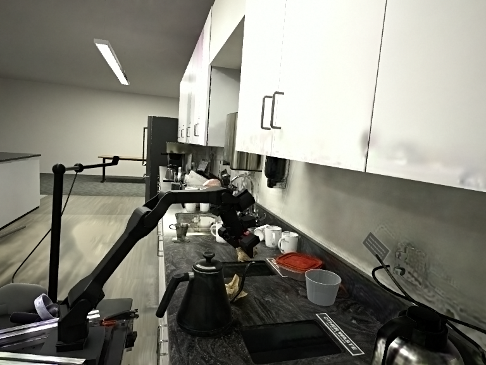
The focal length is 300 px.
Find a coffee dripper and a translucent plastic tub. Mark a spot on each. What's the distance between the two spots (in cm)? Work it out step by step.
Coffee dripper: at (180, 226), depth ≈ 149.3 cm
Translucent plastic tub: at (316, 293), depth ≈ 95.0 cm
Offset across the image ≈ 55.9 cm
Depth offset = 149.3 − 95.0 = 54.3 cm
Straight-line distance = √(offset across the image² + depth offset²) = √(55.9² + 54.3²) = 77.9 cm
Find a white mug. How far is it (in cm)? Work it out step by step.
Location: (289, 239)
Edge pixels: (278, 241), (297, 244)
Size in pixels = √((297 − 278)² + (244 − 241)²) = 19 px
Real size ≈ 9.0 cm
Distance from the camera = focal length × real size / size in pixels = 300 × 9.0 / 19 = 142.1 cm
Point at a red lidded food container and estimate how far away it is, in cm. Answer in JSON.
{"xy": [290, 272], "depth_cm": 112.5}
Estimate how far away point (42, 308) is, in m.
0.889
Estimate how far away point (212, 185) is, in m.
2.224
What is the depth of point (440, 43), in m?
0.380
